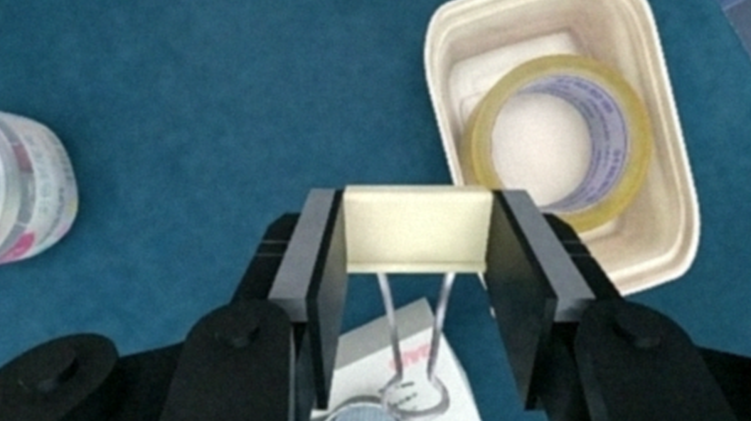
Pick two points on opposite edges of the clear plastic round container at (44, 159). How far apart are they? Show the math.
Physical span ~ 9.0 cm
Edges: (23, 116), (23, 259)
Span in the image = 259 - 116 = 143 px
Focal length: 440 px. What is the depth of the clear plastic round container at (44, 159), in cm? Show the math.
Distance = focal length * physical span / span in the image = 440 * 9.0 / 143 = 27.7 cm
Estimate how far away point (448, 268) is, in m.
0.096
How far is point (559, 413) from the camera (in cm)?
5.9
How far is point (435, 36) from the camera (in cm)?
24.7
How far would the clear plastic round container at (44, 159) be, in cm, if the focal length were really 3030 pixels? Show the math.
Distance = focal length * physical span / span in the image = 3030 * 9.0 / 143 = 190.7 cm
